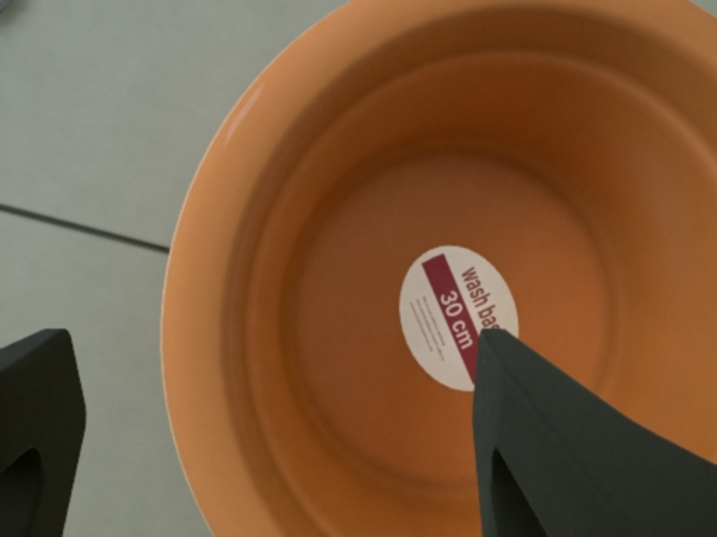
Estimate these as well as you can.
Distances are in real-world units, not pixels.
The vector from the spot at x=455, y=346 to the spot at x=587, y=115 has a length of 0.132 m.
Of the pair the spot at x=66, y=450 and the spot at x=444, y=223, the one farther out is the spot at x=444, y=223.
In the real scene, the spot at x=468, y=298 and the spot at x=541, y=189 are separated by 0.071 m, point to point.
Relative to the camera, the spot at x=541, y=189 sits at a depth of 0.458 m.
